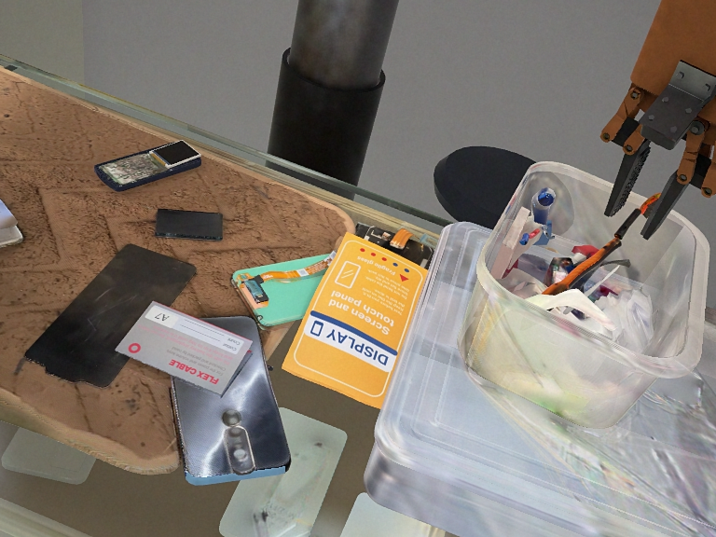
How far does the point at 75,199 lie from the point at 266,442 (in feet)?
1.135

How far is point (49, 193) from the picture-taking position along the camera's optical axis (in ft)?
2.331

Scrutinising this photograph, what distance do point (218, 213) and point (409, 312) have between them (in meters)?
0.229

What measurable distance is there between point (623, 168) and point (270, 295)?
0.328m

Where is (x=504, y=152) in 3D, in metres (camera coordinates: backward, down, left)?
(-1.811, -0.300, -0.379)

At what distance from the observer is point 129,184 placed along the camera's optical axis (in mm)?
736

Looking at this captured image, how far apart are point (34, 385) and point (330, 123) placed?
0.602 m

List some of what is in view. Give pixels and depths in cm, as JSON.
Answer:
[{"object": "smartphone", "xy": [240, 449], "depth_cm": 52.5}, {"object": "parts packet", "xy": [171, 342], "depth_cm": 58.2}, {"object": "black screen sheet", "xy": [99, 306], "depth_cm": 61.1}, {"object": "dark blue phone chassis", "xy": [189, 164], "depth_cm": 78.7}]

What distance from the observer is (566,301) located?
48.8 centimetres

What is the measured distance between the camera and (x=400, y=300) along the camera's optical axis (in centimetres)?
68.8

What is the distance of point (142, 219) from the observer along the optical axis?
0.712 m

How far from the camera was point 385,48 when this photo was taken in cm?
99.9

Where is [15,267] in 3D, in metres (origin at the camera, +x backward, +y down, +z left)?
(-0.625, -0.001, 0.305)

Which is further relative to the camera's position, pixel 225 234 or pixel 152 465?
pixel 225 234

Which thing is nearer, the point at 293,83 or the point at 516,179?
the point at 293,83

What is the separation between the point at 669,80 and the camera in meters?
0.461

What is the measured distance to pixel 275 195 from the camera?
795 millimetres

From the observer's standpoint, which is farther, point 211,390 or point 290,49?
point 290,49
